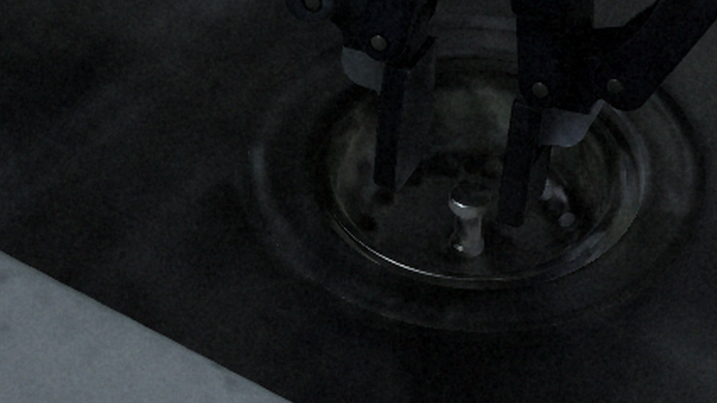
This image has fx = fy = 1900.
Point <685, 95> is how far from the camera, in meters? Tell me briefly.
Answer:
Looking through the camera, point <685, 95> is about 0.506 m away.
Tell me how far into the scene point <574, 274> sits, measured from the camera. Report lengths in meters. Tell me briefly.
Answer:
The camera's distance to point <574, 274> comes out to 0.462 m.
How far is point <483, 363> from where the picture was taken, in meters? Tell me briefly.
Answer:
Point <483, 363> appears at a camera distance of 0.439 m.
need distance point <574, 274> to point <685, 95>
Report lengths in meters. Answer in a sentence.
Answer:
A straight line from point <574, 274> to point <685, 95> would be 0.073 m long.
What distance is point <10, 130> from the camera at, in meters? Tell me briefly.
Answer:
The camera is separated from point <10, 130> by 0.482 m.
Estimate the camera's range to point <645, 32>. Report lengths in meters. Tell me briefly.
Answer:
Point <645, 32> sits 0.436 m from the camera.
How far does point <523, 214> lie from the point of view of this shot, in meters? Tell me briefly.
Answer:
Point <523, 214> has a depth from the camera of 0.480 m.
